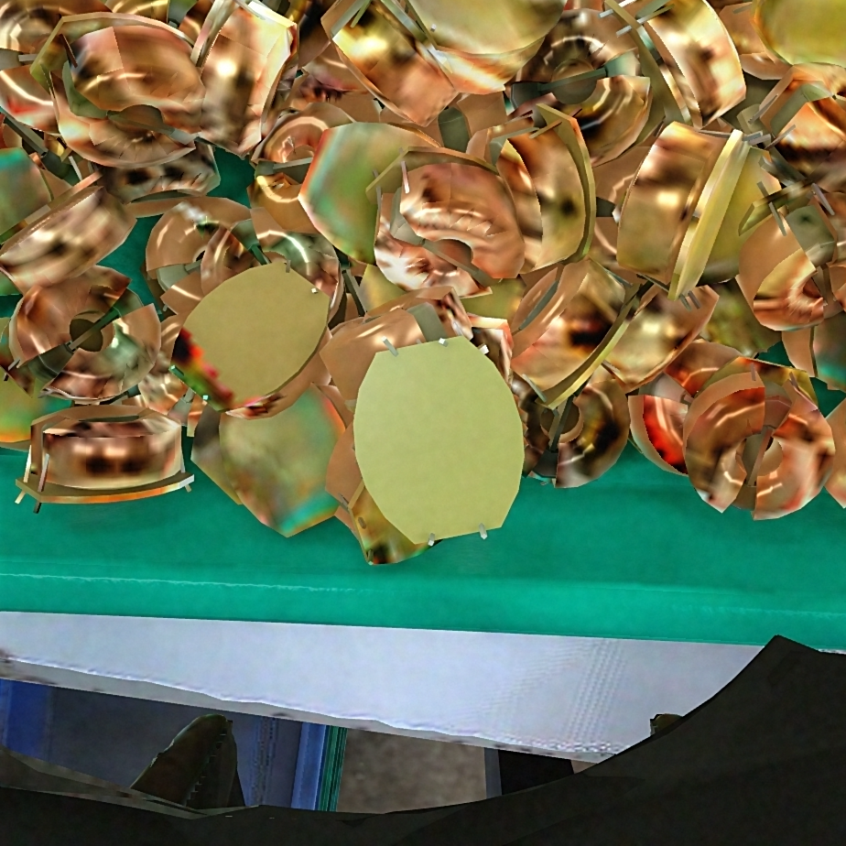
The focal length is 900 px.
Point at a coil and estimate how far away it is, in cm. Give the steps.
Pixel: (415, 441)
Edge pixels: (438, 340), (440, 539)
Span in the image = sqrt((440 - 438)^2 + (539 - 340)^2) = 199 px
Physical span ≈ 3.3 cm
Distance = focal length * physical span / span in the image = 900 * 3.3 / 199 = 14.9 cm
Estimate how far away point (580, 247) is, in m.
0.185
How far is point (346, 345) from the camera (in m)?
0.168
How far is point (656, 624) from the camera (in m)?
0.175
